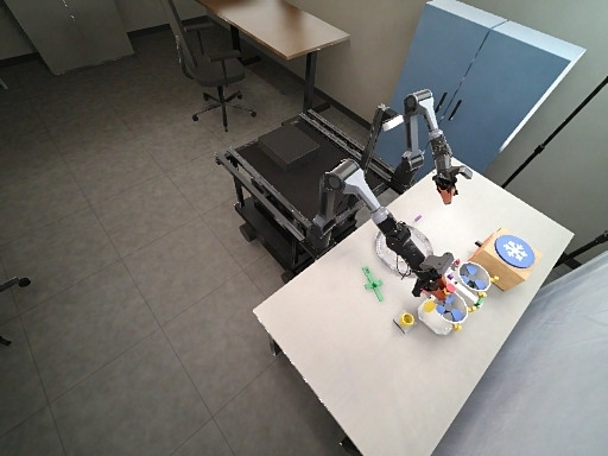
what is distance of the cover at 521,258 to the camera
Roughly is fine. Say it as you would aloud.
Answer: One hundred seven centimetres
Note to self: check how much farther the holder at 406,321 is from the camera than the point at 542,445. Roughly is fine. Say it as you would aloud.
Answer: Thirty-nine centimetres
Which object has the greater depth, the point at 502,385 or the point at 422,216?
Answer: The point at 422,216
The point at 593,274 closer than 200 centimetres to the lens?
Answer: Yes
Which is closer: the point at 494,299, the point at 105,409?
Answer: The point at 494,299
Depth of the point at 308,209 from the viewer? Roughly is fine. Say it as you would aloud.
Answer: One hundred thirty-three centimetres
